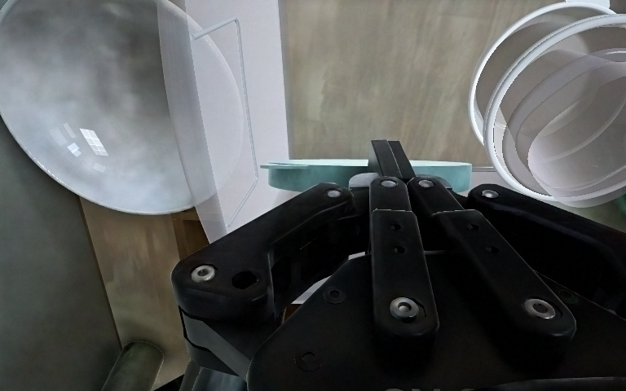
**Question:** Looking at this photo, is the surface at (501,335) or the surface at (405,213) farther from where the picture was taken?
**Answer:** the surface at (405,213)

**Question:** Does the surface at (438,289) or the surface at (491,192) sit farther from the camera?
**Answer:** the surface at (491,192)

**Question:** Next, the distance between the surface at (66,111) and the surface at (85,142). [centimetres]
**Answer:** 2.3 cm

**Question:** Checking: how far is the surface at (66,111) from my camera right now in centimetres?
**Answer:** 25.6 cm

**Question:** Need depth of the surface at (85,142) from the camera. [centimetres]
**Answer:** 26.6 cm

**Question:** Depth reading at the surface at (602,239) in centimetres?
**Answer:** 9.8 cm

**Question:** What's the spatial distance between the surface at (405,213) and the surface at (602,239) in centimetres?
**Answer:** 5.0 cm

